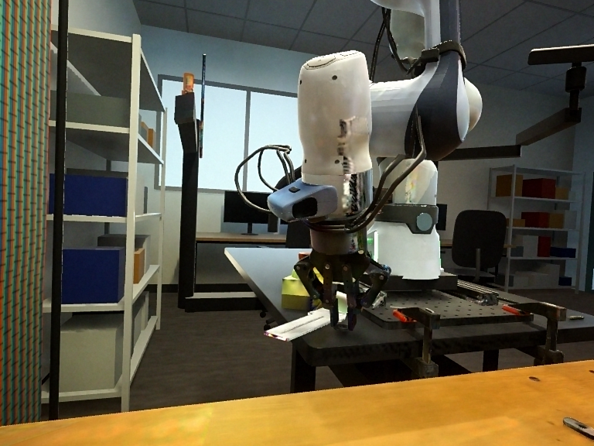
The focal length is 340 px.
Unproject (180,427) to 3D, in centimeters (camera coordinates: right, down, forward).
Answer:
(-7.9, 13.9, 23.3)

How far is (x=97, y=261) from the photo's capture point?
163.2 centimetres

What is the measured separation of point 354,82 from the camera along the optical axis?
0.364m

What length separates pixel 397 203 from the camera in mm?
660

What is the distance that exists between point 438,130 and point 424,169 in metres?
0.276

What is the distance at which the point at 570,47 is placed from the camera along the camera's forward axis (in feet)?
2.263

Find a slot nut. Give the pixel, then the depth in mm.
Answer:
[571,424], 252 mm

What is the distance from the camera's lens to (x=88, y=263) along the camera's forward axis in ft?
5.324

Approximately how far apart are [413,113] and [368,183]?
0.094 m

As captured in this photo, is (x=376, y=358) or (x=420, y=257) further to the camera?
(x=420, y=257)

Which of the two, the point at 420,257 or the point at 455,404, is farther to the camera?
the point at 420,257

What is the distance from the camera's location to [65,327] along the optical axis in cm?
168.5

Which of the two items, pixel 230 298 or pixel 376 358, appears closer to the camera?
pixel 376 358

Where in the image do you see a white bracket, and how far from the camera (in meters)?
[302, 323], 0.517 meters

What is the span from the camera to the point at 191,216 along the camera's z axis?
0.744m

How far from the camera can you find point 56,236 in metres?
1.147

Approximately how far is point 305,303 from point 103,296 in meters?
1.425

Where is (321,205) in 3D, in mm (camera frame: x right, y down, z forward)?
(28, -20, 395)

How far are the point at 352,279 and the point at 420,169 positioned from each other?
30.6 cm
